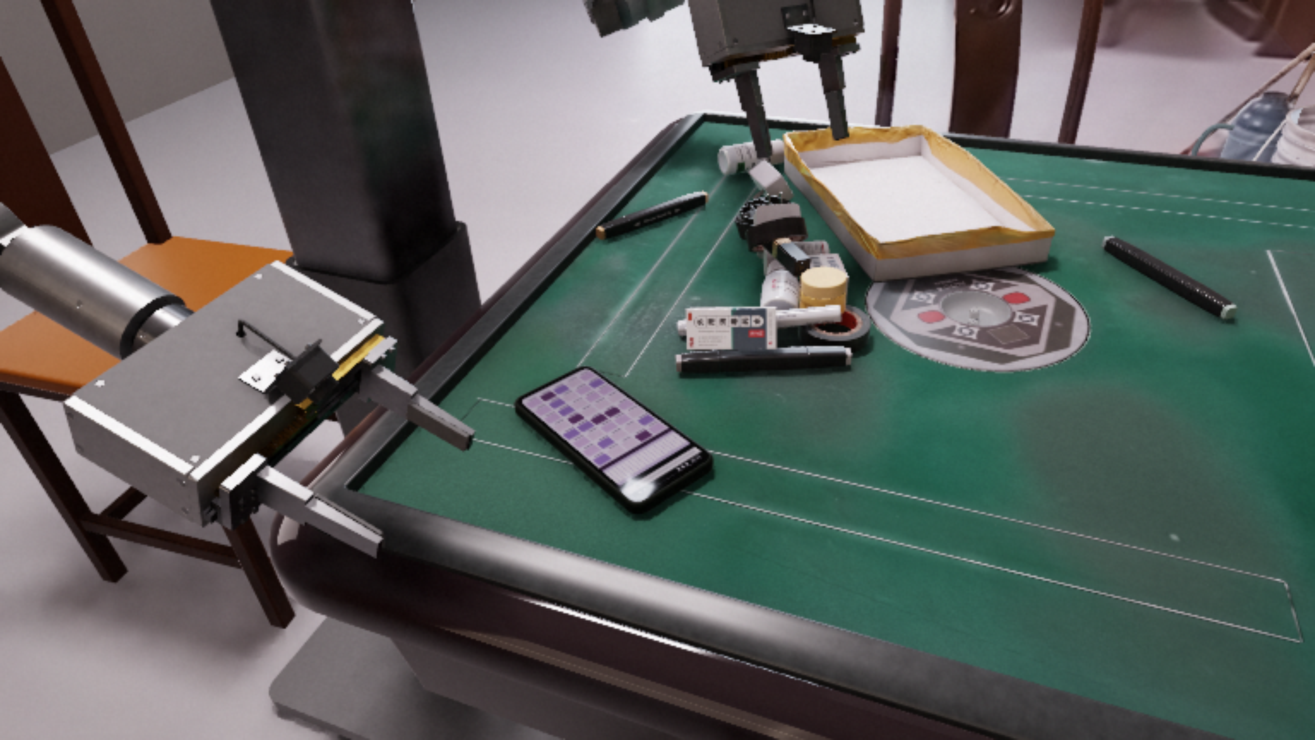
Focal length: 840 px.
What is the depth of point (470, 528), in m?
0.563
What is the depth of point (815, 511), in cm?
58.1
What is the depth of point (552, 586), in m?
0.527
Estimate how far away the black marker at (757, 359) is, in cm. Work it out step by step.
True span ≈ 7.3 cm
Opposite edges: (721, 361), (808, 357)
Span in pixels = √((808 − 721)² + (361 − 357)²) = 87 px
Distance = focal length × true span ÷ span in pixels = 840 × 7.3 ÷ 87 = 70.5 cm
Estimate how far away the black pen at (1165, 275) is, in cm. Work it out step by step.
True span ≈ 7.1 cm
Opposite edges: (1130, 255), (1191, 290)
Span in pixels = √((1191 − 1130)² + (290 − 255)²) = 70 px
Distance = focal length × true span ÷ span in pixels = 840 × 7.1 ÷ 70 = 85.2 cm
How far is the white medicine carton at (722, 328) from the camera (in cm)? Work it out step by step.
True span ≈ 7.5 cm
Opposite edges: (687, 328), (775, 328)
Span in pixels = 775 − 687 = 88 px
Distance = focal length × true span ÷ span in pixels = 840 × 7.5 ÷ 88 = 71.6 cm
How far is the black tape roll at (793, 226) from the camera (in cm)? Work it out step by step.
True span ≈ 5.9 cm
Opposite edges: (746, 240), (806, 225)
Span in pixels = √((806 − 746)² + (240 − 225)²) = 62 px
Distance = focal length × true span ÷ span in pixels = 840 × 5.9 ÷ 62 = 79.9 cm
